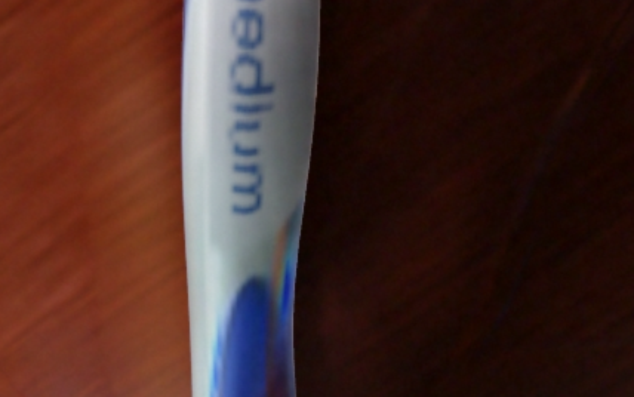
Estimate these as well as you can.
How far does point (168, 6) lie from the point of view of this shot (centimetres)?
That's 20.3cm.
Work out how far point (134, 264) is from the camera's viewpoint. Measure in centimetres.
It's roughly 22.0cm from the lens.
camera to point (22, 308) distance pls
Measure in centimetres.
I'd estimate 22.1cm.
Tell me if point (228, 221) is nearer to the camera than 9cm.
No.
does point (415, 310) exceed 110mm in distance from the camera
Yes.
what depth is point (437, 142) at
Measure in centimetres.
I'd say 21.6cm.
